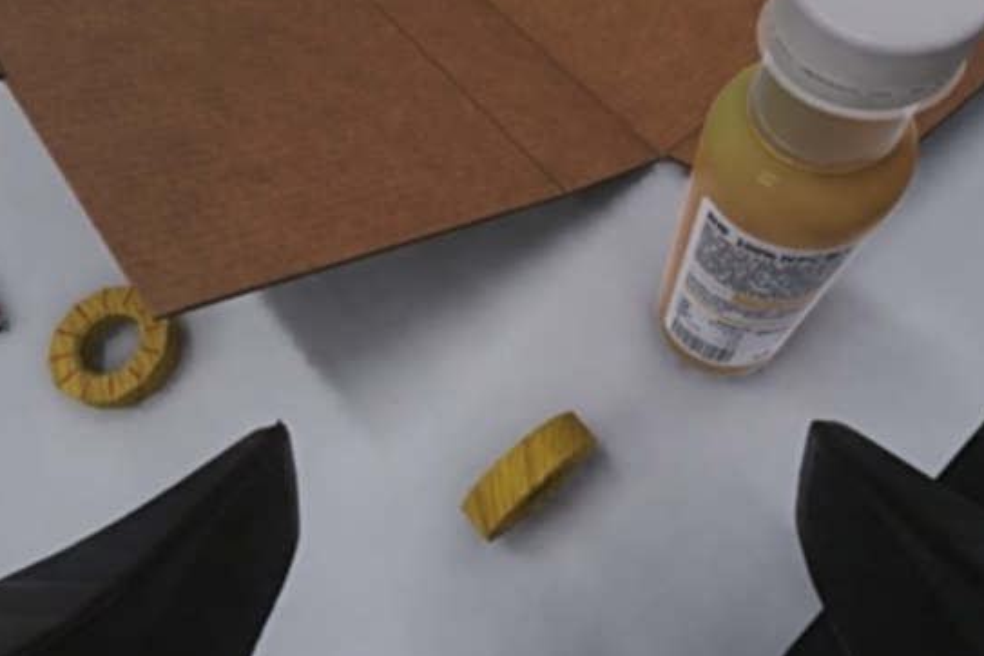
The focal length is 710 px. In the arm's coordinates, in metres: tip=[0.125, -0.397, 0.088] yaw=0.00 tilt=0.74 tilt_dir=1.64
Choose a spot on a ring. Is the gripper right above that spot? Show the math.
Ring: at (153, 368)
Where the gripper would land: (565, 531)
Offset right in the image ≈ -0.172 m
Offset up in the image ≈ 0.064 m
Image right, in the arm's axes = (cos(yaw), sin(yaw)) = (cos(0.00), sin(0.00)) = (1.000, 0.000)
Image up, in the arm's axes = (-sin(yaw), cos(yaw)) = (0.000, 1.000)
Move = offset right × image right + offset up × image up = -0.172 × (1.000, 0.000) + 0.064 × (0.000, 1.000) = (-0.172, 0.064) m
Goal = tip + move = (0.125, -0.397) + (-0.172, 0.064) = (-0.047, -0.333) m
Length of the move = √((-0.172)² + 0.064²) = 0.184 m
Lined up (within 0.02 m)? 0.184 ≥ 0.02, so no
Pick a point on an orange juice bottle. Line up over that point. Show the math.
Orange juice bottle: at (776, 260)
Where the gripper would land: (565, 531)
Offset right in the image ≈ 0.060 m
Offset up in the image ≈ 0.060 m
Image right, in the arm's axes = (cos(yaw), sin(yaw)) = (cos(0.00), sin(0.00)) = (1.000, 0.000)
Image up, in the arm's axes = (-sin(yaw), cos(yaw)) = (0.000, 1.000)
Move = offset right × image right + offset up × image up = 0.060 × (1.000, 0.000) + 0.060 × (0.000, 1.000) = (0.060, 0.060) m
Goal = tip + move = (0.125, -0.397) + (0.060, 0.060) = (0.185, -0.337) m
Length of the move = √(0.060² + 0.060²) = 0.085 m
Lined up before the move (within 0.02 m)? 0.085 ≥ 0.02, so no
